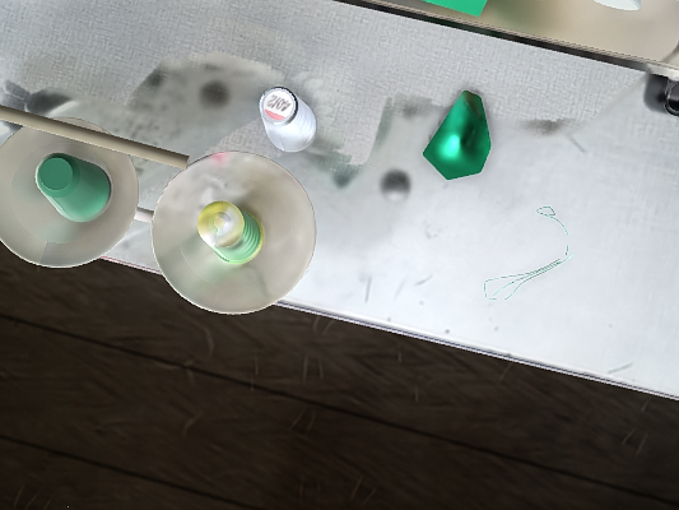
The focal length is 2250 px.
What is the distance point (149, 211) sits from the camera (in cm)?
175.2

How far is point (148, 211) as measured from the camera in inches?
68.94

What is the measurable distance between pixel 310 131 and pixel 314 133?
17mm

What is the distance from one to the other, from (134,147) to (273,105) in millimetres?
455

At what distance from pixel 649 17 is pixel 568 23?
65 millimetres

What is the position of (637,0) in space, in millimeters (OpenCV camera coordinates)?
(214, -182, 1612)

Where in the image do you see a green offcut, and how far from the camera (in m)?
(451, 152), 1.808 m

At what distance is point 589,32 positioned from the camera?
1817 millimetres

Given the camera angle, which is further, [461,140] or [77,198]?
[461,140]

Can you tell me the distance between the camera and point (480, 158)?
1808mm

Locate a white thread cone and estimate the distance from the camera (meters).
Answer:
(279, 106), 1.711 meters

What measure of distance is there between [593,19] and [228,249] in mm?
381

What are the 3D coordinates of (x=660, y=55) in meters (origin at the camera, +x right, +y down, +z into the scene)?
(0.259, -0.161, 1.812)

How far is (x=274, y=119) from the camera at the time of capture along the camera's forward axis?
1.711 meters

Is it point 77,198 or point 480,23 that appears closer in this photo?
point 77,198

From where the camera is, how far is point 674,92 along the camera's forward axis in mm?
1812

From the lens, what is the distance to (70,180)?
64.43 inches

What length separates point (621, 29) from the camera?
5.957 feet

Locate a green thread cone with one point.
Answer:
[82,203]

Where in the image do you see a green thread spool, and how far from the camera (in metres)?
(224, 233), 1.629 metres
